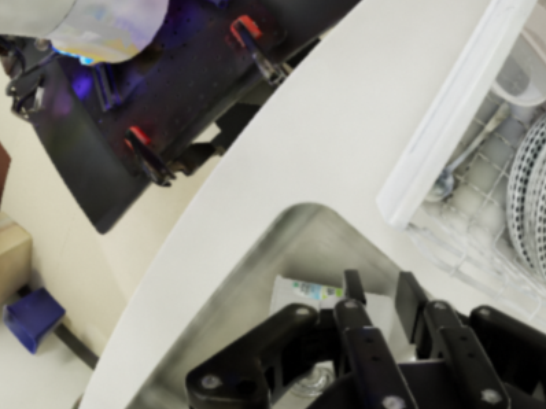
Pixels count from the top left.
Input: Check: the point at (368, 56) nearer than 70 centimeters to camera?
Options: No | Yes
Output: Yes
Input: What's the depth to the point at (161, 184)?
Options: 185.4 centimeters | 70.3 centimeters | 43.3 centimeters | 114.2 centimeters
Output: 43.3 centimeters
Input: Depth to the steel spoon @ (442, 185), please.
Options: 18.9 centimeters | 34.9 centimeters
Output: 34.9 centimeters
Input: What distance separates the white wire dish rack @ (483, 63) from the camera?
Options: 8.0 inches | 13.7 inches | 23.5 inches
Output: 8.0 inches
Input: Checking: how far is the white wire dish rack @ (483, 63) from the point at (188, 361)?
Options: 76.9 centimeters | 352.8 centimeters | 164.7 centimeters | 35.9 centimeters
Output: 76.9 centimeters
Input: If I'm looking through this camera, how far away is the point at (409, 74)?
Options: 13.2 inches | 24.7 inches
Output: 13.2 inches
